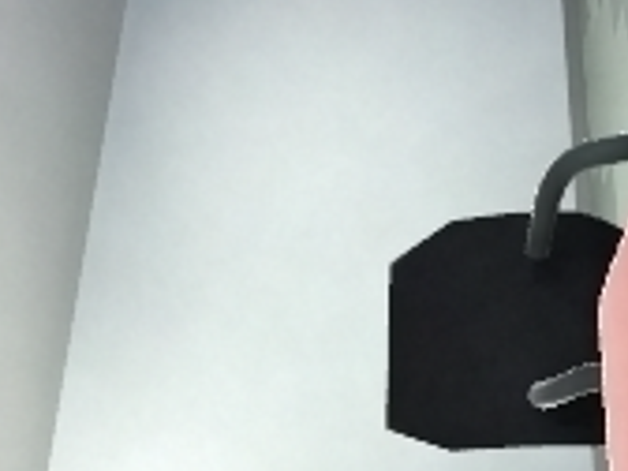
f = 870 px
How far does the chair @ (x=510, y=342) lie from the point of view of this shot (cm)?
157.0

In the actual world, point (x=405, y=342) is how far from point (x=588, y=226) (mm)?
420

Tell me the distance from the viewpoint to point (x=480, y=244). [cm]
167.9

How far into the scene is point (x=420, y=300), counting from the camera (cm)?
169.1

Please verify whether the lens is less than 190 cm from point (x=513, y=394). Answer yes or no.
Yes

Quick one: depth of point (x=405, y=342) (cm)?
167.0

